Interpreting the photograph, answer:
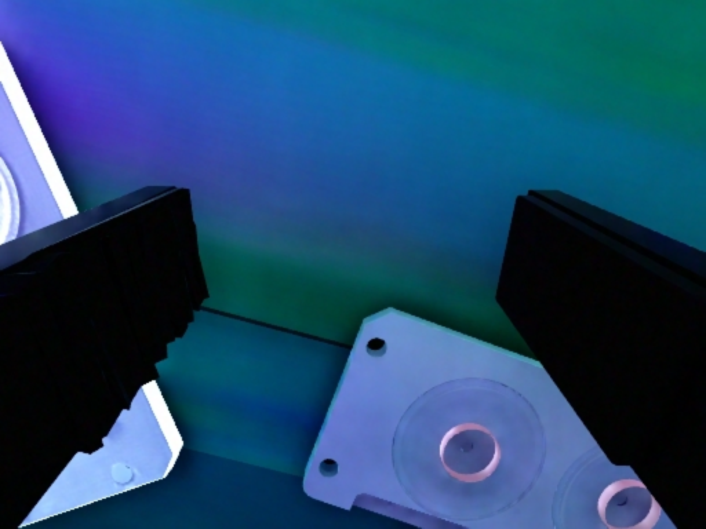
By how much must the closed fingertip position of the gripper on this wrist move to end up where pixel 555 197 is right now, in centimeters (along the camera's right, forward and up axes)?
(4.1, -1.2, 1.0)

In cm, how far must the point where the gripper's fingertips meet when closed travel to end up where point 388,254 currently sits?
4.2

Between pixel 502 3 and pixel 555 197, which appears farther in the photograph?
pixel 502 3

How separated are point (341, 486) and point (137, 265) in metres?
0.108

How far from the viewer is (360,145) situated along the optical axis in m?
0.119

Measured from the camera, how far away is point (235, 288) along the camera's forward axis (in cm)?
12.5

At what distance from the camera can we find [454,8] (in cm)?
11.4

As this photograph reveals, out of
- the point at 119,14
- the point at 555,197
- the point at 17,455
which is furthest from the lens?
the point at 119,14

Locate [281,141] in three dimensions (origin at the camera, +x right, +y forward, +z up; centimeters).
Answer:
(-2.4, 11.9, 4.2)

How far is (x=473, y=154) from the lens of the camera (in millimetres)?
120

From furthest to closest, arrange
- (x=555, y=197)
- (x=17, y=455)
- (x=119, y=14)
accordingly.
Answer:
1. (x=119, y=14)
2. (x=555, y=197)
3. (x=17, y=455)

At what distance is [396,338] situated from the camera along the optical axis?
0.119 m

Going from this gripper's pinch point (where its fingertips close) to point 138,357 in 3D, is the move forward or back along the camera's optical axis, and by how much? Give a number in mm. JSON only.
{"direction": "back", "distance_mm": 24}

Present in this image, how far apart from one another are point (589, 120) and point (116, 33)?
158 mm

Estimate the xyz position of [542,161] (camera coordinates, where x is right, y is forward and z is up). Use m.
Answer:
(0.065, 0.120, 0.035)

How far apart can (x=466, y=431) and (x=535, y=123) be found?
0.360ft

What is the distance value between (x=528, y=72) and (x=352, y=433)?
0.136 metres

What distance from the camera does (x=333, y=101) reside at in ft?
0.384

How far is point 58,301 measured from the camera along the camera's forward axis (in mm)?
43

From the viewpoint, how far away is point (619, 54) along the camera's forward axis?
116 millimetres

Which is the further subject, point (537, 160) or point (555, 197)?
point (537, 160)

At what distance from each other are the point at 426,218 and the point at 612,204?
6.5 cm

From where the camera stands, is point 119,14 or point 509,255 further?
point 119,14

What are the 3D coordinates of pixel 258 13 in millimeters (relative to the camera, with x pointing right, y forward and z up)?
(-30, 113, 81)

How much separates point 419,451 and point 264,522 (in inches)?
2.69

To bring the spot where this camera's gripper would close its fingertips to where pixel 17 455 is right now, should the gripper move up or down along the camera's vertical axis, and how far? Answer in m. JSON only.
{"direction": "down", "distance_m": 0.026}

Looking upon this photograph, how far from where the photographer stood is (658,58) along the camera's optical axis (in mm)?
116
